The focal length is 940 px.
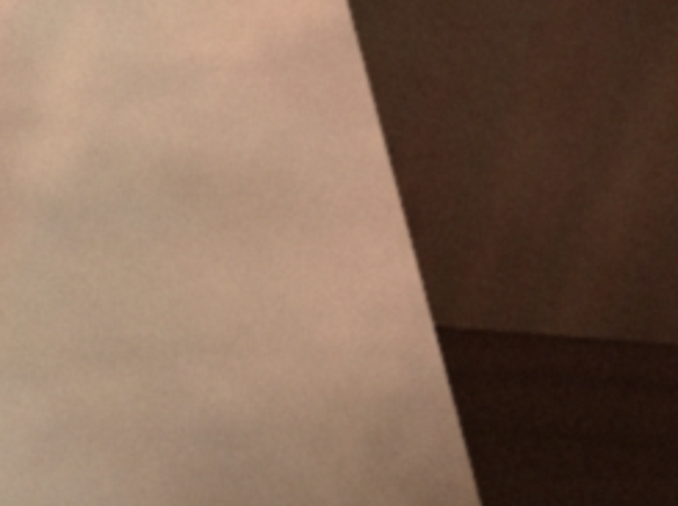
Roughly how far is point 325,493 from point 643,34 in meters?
0.29

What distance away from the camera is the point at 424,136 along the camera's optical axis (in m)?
0.32

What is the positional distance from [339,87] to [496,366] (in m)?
0.29

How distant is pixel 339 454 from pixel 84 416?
11 millimetres

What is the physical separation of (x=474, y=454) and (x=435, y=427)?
277 mm

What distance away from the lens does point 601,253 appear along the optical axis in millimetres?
350

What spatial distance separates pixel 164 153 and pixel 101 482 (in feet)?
0.09

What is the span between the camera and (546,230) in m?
0.34

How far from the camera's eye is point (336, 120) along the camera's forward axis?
6.4 cm

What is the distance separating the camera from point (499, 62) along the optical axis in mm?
303

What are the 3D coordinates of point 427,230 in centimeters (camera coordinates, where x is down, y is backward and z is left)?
(-0.7, -33.7, -3.0)

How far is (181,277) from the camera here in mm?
49

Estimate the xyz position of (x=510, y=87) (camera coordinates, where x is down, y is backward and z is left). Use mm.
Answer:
(-51, -309, -52)

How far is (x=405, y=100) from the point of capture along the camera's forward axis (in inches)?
12.09

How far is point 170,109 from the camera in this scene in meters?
0.06

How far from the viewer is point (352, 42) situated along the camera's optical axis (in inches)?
2.93

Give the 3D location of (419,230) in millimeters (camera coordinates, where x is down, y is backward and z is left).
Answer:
(-7, -336, -27)
